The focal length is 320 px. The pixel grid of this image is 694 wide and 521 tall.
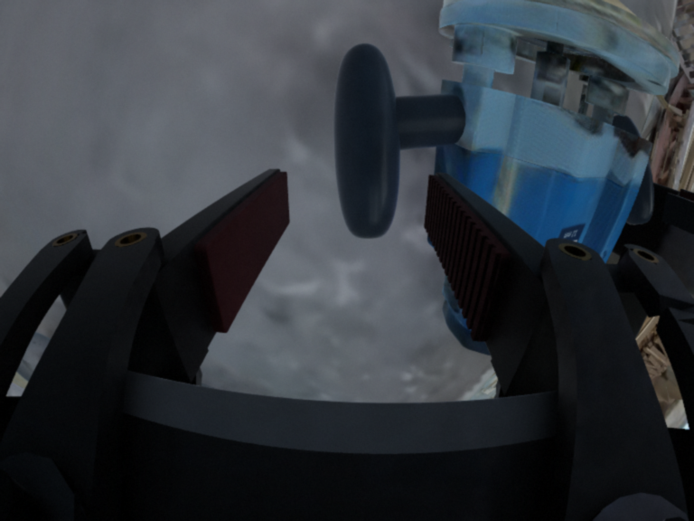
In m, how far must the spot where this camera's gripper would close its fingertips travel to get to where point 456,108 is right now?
0.080

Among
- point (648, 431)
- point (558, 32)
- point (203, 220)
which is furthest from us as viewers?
point (558, 32)

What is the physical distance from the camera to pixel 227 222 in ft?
0.220

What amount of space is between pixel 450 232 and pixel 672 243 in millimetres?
534

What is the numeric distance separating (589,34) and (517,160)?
0.080 meters

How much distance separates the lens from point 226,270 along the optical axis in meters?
0.066

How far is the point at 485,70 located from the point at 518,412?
0.565 ft

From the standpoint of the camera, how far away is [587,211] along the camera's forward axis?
167 mm

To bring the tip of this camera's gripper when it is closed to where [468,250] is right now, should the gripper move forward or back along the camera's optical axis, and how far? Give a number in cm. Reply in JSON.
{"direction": "back", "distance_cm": 5.2}

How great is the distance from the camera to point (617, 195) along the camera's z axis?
0.151 meters

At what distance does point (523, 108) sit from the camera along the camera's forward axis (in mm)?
136

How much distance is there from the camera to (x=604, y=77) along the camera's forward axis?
0.147 m

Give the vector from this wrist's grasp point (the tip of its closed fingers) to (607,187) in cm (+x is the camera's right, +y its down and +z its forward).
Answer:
(16.7, -2.3, 3.5)

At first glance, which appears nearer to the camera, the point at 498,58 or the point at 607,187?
the point at 498,58

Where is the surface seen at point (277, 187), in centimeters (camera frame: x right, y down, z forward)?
(-2.4, -2.5, 10.6)

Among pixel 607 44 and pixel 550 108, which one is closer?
pixel 607 44

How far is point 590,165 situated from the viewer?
139 mm

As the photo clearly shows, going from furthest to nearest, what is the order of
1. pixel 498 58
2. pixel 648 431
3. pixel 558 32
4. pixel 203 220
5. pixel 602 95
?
pixel 602 95 → pixel 498 58 → pixel 558 32 → pixel 203 220 → pixel 648 431

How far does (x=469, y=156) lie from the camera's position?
0.510ft

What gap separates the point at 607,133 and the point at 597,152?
0.60 inches

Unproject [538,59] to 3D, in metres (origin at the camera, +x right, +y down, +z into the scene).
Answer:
(0.122, -0.129, 0.151)

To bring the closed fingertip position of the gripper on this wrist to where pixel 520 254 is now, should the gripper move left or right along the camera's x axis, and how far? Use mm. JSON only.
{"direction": "right", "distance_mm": 27}

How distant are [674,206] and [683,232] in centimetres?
31.9

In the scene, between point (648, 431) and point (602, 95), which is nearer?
point (648, 431)

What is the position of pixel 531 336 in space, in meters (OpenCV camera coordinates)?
(0.030, 0.012, 0.045)

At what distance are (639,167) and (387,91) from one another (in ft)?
0.557

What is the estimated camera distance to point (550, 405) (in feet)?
0.076
